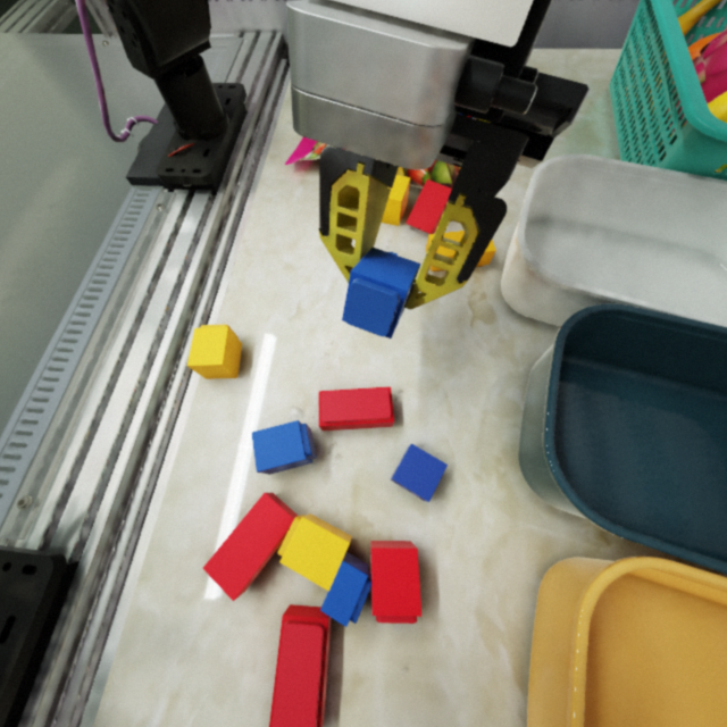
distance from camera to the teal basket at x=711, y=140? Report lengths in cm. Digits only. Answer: 26.0
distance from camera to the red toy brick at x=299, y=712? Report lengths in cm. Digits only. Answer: 15.3
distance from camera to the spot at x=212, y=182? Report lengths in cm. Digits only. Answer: 38.6
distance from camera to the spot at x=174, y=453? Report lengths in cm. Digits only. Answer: 26.1
